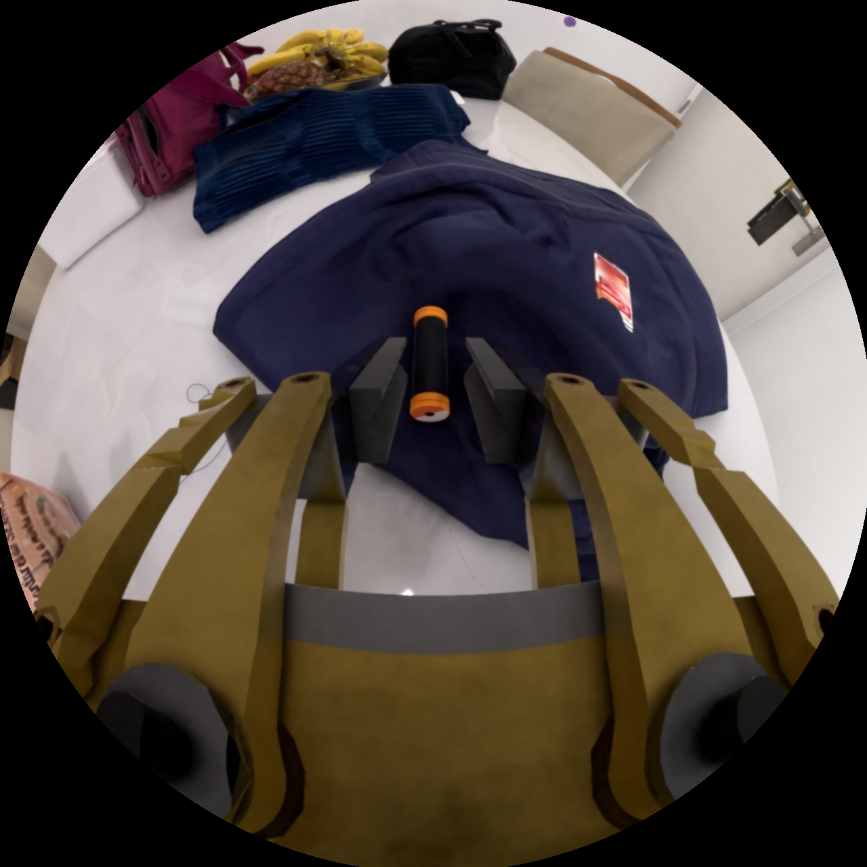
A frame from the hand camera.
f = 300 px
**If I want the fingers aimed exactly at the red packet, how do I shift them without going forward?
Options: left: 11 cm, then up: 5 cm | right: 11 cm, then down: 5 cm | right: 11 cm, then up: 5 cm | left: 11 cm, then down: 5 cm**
right: 11 cm, then up: 5 cm

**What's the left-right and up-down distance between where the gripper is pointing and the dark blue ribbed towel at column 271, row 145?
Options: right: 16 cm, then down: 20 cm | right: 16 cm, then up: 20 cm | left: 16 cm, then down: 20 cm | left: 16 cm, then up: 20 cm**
left: 16 cm, then up: 20 cm

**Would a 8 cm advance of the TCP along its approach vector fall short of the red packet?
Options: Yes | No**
No

